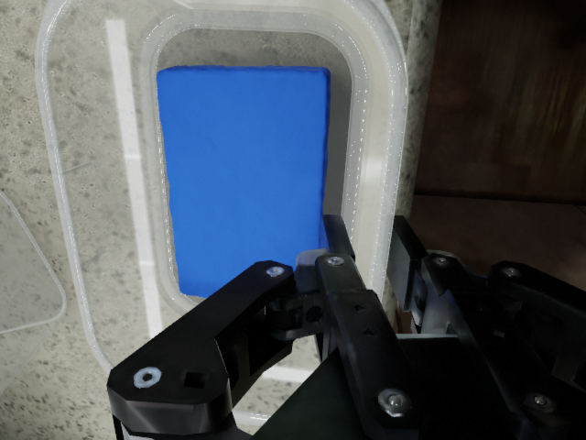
As seen in the photo, which lies farther from the camera: point (579,375) or point (461,46)?
Answer:
point (461,46)
what depth is point (260,323) at
Answer:
roughly 13.3 cm
How far does point (264,69) lie from the point of view of this shot?
Answer:
roughly 17.3 cm
is point (386,352) more distant from the lens than point (557,338)
Reply YES or NO.
Answer:
NO
